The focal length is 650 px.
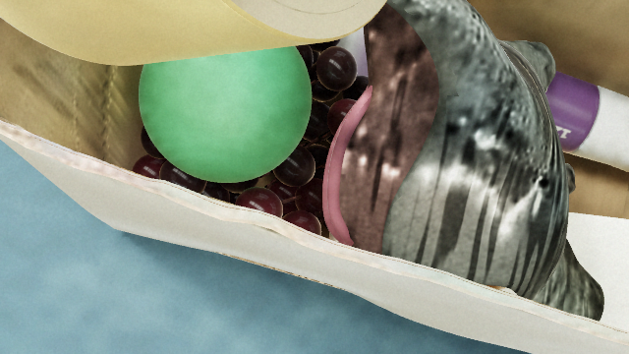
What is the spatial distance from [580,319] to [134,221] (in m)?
0.15

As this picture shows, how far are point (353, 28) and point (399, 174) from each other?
0.308ft

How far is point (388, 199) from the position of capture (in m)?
0.21

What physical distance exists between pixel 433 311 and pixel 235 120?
9.9 cm

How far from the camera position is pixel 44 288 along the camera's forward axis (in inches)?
11.24

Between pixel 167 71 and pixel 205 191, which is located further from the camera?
pixel 205 191

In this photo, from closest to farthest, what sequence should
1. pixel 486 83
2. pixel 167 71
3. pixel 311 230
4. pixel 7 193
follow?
pixel 486 83, pixel 167 71, pixel 311 230, pixel 7 193

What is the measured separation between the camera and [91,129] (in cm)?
21.9

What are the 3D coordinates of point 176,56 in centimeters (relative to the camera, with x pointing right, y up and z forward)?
(-2.7, 2.3, 12.6)

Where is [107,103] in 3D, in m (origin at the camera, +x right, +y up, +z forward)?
(-0.072, 0.026, 0.226)

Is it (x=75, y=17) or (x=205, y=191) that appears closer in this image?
(x=75, y=17)

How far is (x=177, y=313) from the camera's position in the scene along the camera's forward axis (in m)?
0.29

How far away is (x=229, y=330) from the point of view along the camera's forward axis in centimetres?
28.8

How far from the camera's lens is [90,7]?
4.15 inches

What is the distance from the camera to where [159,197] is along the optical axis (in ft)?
0.48

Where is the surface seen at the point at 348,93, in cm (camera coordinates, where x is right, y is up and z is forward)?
(1.5, 3.7, 28.5)

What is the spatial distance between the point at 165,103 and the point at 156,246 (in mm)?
100

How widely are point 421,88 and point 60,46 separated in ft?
0.38

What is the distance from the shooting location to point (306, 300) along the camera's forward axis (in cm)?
29.4

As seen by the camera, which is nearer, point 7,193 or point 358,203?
point 358,203

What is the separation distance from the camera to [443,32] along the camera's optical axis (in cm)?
19.6

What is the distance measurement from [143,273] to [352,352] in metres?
0.10

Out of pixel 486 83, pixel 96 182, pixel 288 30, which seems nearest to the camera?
pixel 288 30
